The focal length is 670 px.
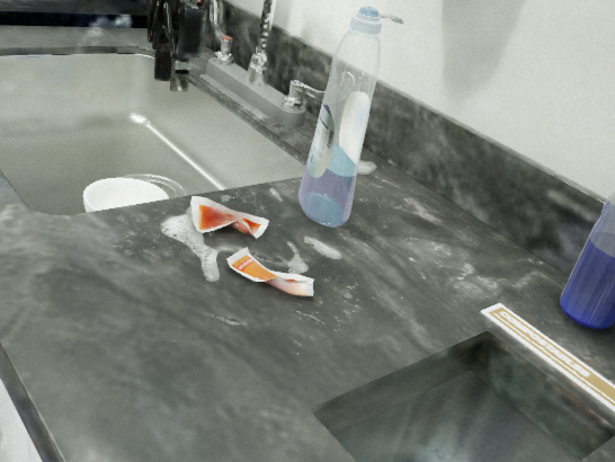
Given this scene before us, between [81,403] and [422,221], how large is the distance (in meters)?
0.496

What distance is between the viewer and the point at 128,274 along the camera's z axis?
2.069 ft

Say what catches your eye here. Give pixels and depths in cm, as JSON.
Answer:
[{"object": "red orange sauce packet", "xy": [205, 221], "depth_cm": 72.6}, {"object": "tap handle", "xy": [215, 28], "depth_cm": 118.8}, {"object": "tap spout", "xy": [272, 2], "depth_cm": 103.8}, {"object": "blue liquid bottle", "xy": [587, 299], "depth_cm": 69.7}, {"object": "clear soap bottle", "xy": [356, 47], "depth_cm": 69.7}]

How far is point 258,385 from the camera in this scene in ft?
1.773

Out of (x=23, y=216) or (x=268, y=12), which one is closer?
(x=23, y=216)

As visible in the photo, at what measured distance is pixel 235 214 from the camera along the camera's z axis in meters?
0.733

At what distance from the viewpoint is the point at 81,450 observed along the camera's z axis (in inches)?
17.85

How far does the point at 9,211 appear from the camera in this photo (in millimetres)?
680

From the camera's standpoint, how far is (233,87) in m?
1.113

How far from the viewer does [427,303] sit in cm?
69.2

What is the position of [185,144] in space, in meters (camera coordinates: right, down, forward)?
(-0.219, -0.155, 1.202)

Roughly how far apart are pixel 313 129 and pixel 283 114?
0.054 meters

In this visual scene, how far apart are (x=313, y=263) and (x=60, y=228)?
26.1 centimetres

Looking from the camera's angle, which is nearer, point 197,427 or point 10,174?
point 197,427

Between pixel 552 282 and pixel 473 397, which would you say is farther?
pixel 473 397

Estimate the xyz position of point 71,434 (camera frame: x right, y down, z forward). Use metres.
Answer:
(-0.162, 0.140, 0.463)

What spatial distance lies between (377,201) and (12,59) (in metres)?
0.669

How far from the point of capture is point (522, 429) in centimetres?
79.0
